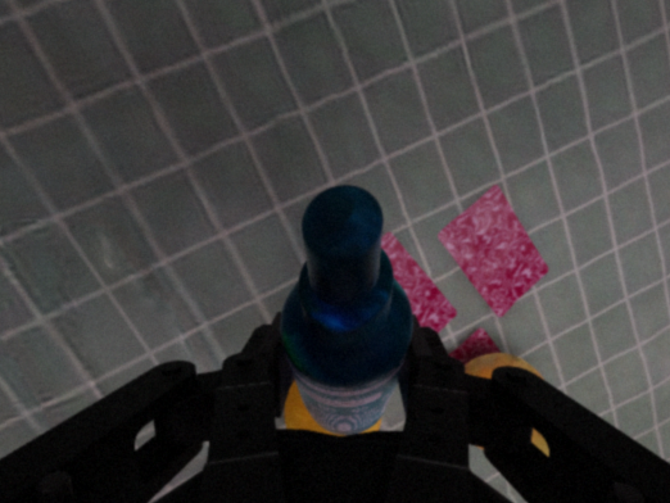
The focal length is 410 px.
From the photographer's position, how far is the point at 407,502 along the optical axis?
5.7 centimetres

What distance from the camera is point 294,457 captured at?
78mm

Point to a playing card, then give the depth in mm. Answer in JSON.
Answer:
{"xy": [494, 263], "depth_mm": 304}

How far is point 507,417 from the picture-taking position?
10.1 centimetres

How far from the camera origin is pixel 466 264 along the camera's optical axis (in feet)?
0.980

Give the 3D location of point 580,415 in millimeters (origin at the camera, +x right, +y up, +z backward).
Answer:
(55, -37, -88)

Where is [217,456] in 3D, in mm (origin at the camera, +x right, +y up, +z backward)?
(-20, -35, -70)

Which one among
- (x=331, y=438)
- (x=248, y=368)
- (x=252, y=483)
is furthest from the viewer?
(x=248, y=368)

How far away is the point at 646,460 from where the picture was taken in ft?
0.244

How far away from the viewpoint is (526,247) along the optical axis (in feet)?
1.010

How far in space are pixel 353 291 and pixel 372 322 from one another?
0.58 inches

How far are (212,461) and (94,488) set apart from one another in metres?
0.033

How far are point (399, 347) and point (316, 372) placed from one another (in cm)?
2.5

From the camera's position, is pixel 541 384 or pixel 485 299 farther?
pixel 485 299

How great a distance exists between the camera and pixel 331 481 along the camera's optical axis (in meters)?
0.071

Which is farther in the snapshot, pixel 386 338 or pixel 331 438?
pixel 386 338

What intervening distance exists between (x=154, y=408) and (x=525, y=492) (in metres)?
0.090

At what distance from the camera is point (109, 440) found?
8.4 centimetres
